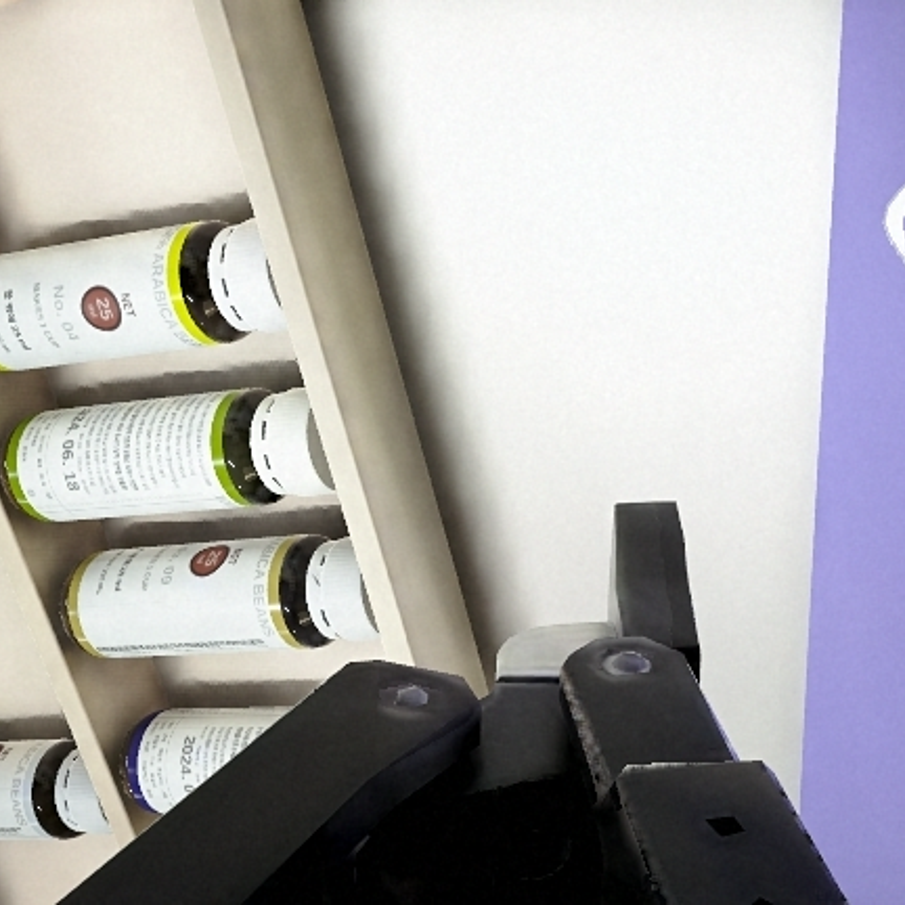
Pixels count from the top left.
### How far forward is point (x=748, y=727), measured from the fingertips along where the gripper points? I need it in cm. Digits only.
11.2

### Lateral offset direction of the bottle at pixel (x=156, y=453) relative to the TCP: left or right?
left

### Is point (x=59, y=434) on the gripper's right or left side?
left

### Along the line the hand is pointing, how far ahead of the fingertips does the bottle at pixel (x=156, y=453) lie? I need it in cm. Digits only.
12.4

### How far is point (x=853, y=313) displaced sideways from the gripper fingers? I need it in cm. Digits only. Count left as positive.
-2.5

